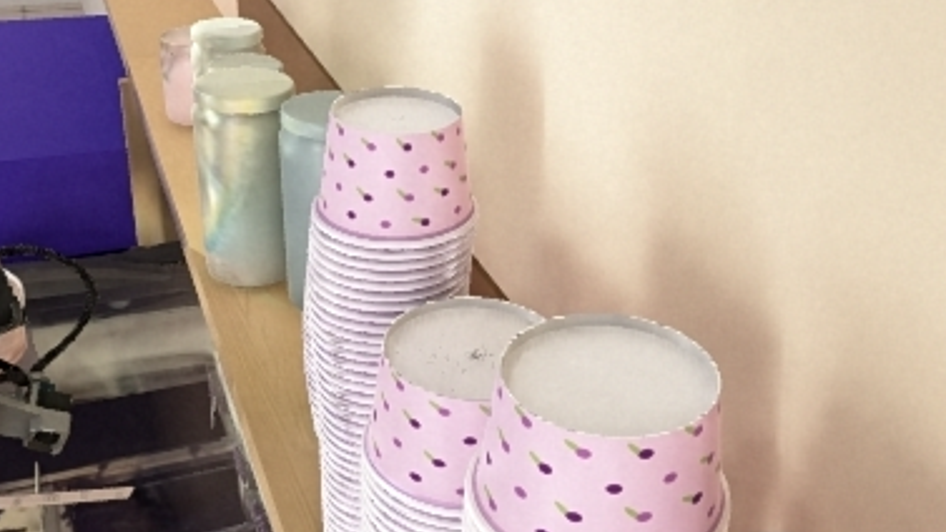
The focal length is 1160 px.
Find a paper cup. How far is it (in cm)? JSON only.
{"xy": [616, 392], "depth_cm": 48.5}
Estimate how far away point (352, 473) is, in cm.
72.0
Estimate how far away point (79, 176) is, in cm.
164.3
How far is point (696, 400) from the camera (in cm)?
48.5
